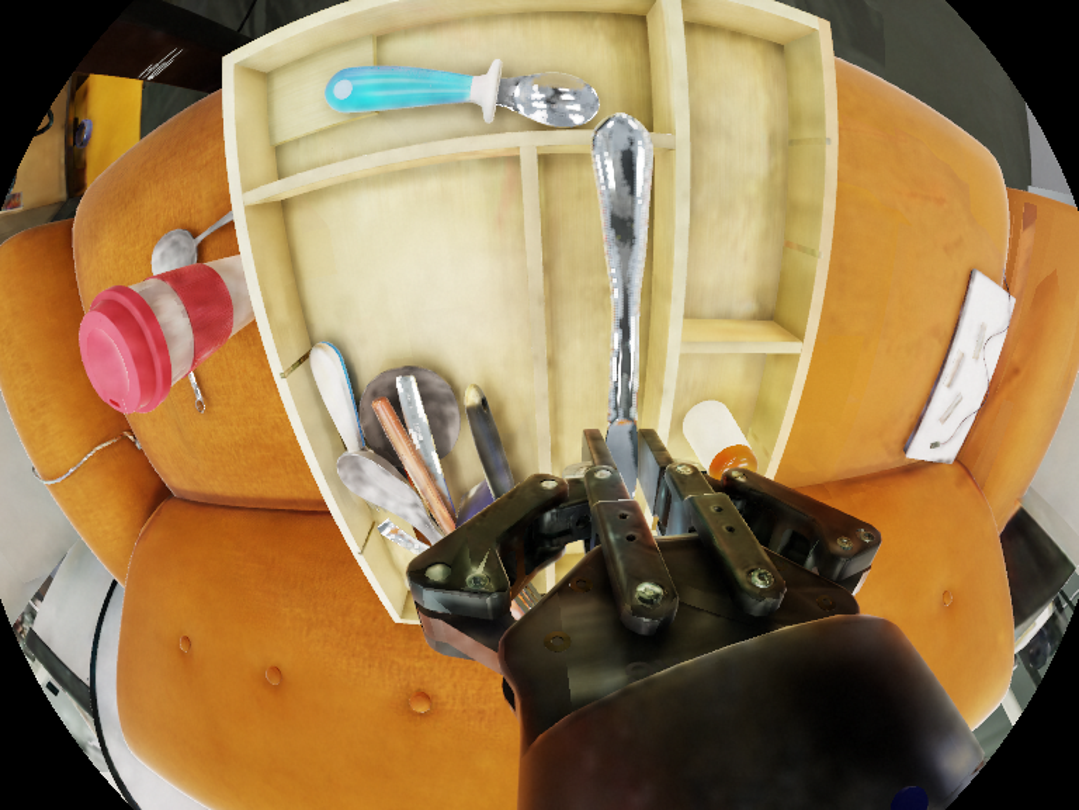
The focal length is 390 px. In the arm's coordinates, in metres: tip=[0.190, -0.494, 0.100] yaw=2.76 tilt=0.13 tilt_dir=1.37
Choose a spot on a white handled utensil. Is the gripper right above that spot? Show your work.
White handled utensil: at (323, 362)
Where the gripper would land: (595, 385)
Gap right in the picture: about -0.158 m
Gap up in the picture: about 0.024 m
Picture right, in the arm's axes = (cos(yaw), sin(yaw)) = (cos(2.76), sin(2.76)) = (-0.928, 0.372)
Picture up, in the arm's axes = (-sin(yaw), cos(yaw)) = (-0.372, -0.928)
Move = gap right * picture right + gap up * picture up = -0.158 * (-0.928, 0.372) + 0.024 * (-0.372, -0.928) = (0.138, -0.081) m
New position = tip + move = (0.190, -0.494) + (0.138, -0.081) = (0.328, -0.575) m
Length of the move = sqrt(0.138^2 + (-0.081)^2) = 0.160 m
Lined up (within 0.02 m)? 0.160 >= 0.02, so no
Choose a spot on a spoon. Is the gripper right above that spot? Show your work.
Spoon: at (377, 484)
Where the gripper would land: (595, 385)
Gap right in the picture: about -0.141 m
Gap up in the picture: about -0.064 m
Picture right, in the arm's axes = (cos(yaw), sin(yaw)) = (cos(2.76), sin(2.76)) = (-0.928, 0.372)
Picture up, in the arm's axes = (-sin(yaw), cos(yaw)) = (-0.372, -0.928)
Move = gap right * picture right + gap up * picture up = -0.141 * (-0.928, 0.372) + (-0.064) * (-0.372, -0.928) = (0.155, 0.007) m
New position = tip + move = (0.190, -0.494) + (0.155, 0.007) = (0.345, -0.487) m
Length of the move = sqrt(0.155^2 + 0.007^2) = 0.155 m
Lined up (within 0.02 m)? 0.155 >= 0.02, so no
